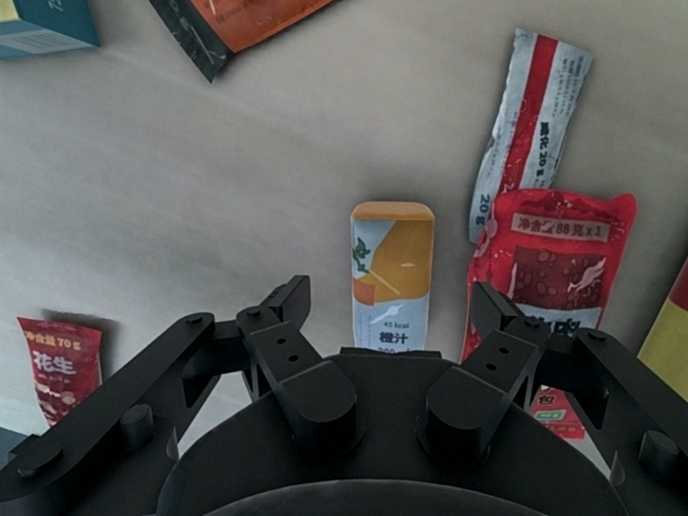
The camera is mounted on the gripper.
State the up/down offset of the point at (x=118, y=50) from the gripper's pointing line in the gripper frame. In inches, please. up by 5.9
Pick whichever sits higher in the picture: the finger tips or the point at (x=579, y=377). The finger tips
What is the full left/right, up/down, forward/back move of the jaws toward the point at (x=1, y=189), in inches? left by 13.1, up by 1.9 and forward by 3.2
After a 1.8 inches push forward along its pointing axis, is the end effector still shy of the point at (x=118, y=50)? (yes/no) Yes
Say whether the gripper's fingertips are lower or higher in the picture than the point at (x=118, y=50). Lower
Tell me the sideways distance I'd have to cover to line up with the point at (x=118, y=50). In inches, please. left by 7.9
